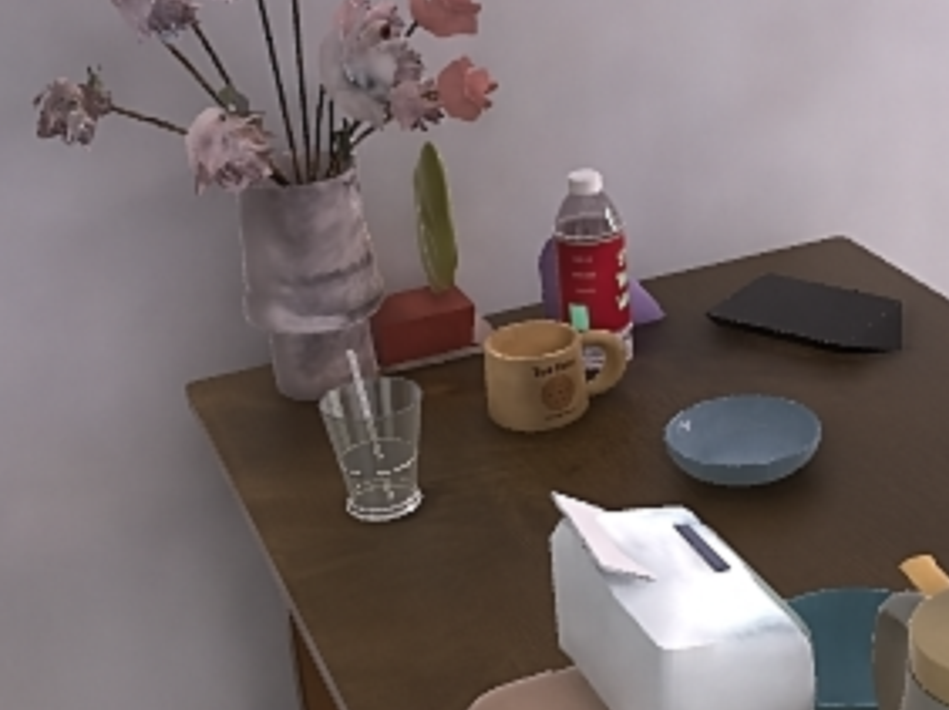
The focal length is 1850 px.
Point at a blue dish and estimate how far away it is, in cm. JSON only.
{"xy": [725, 452], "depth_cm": 164.6}
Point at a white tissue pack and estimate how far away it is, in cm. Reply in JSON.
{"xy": [684, 630], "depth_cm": 84.9}
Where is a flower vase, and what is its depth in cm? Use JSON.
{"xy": [321, 321], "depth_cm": 175.2}
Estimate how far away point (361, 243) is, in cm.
177.4
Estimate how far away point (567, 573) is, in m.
0.925
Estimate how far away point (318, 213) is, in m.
1.728
